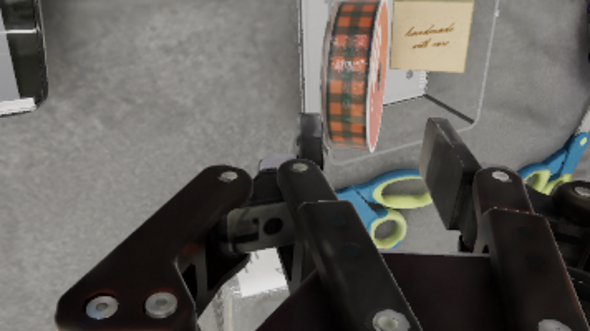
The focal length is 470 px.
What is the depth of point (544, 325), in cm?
7.4
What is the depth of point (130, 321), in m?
0.08
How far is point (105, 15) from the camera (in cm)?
27.4
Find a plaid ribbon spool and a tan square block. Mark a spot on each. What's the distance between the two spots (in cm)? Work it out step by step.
Plaid ribbon spool: pixel (342, 86), depth ≈ 25.8 cm
Tan square block: pixel (446, 33), depth ≈ 32.4 cm
Gap across the image ≈ 9.3 cm
Depth gap = 32.4 − 25.8 = 6.6 cm
Distance = √(gap across the image² + depth gap²) = √(9.3² + 6.6²) = 11.4 cm
